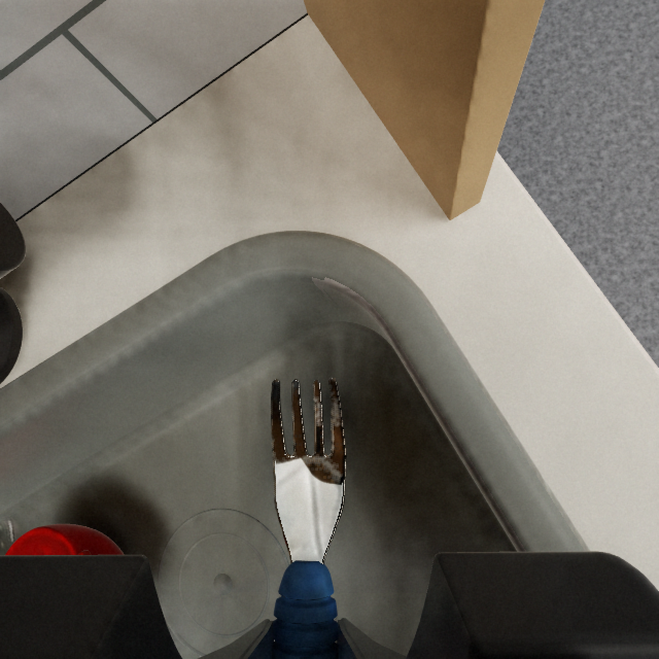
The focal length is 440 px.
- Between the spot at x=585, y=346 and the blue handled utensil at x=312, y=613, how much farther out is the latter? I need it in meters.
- 0.025 m
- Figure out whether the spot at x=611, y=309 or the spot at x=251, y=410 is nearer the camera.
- The spot at x=611, y=309
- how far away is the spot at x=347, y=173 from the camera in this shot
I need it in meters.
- 0.120 m
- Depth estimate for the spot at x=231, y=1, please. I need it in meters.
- 0.114 m
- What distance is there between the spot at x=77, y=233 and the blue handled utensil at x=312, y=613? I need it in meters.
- 0.134 m
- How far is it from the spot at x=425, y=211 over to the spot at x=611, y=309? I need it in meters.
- 0.050 m
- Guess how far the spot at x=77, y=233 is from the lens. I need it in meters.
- 0.136 m
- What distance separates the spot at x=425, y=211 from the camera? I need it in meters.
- 0.114 m
